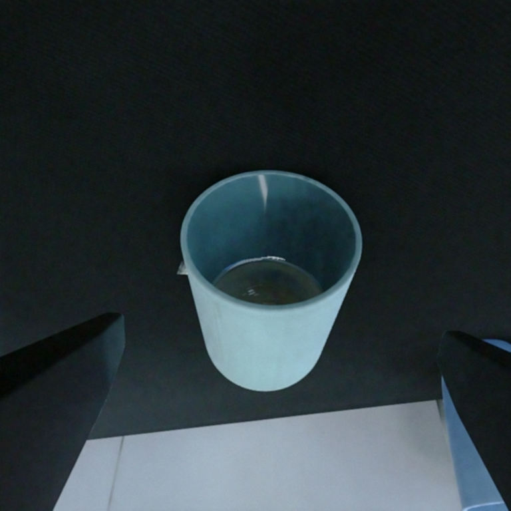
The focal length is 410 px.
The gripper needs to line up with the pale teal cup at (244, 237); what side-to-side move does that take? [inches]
0.5 in left
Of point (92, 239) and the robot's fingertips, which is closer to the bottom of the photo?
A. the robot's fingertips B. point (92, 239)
A
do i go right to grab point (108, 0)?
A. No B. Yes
A
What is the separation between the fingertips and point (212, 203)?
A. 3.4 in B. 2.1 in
A
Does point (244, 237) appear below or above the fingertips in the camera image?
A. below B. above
B
